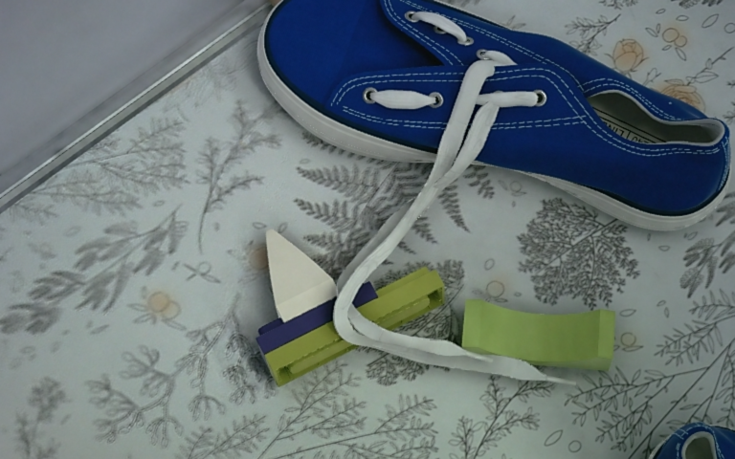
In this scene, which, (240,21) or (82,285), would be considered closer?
(82,285)

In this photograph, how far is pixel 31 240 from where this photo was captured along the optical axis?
3.259ft

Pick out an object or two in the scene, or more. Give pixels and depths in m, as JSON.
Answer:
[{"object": "yellow-green rectangular block", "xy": [386, 308], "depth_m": 0.940}, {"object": "green curved block", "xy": [527, 344], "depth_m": 0.956}, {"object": "purple rectangular toy", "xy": [267, 338], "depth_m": 0.938}, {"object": "white block", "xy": [287, 263], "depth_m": 0.956}]

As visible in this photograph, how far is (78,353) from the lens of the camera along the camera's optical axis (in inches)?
38.28

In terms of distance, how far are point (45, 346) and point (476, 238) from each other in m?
0.230

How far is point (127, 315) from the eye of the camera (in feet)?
3.209

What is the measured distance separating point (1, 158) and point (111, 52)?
0.083m

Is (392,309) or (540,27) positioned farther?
(540,27)

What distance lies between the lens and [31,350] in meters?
0.974

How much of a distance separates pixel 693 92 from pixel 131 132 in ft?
0.986

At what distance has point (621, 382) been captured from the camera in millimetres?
957

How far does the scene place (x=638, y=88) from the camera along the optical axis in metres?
0.953

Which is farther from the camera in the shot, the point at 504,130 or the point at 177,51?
the point at 177,51

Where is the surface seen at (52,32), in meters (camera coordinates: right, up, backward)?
(-0.157, 0.098, -0.939)

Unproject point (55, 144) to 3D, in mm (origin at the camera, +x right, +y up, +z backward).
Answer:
(-170, 46, -1029)

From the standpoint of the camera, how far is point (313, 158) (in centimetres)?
100.2

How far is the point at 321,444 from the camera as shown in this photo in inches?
37.49

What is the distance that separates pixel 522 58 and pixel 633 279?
12.8 centimetres
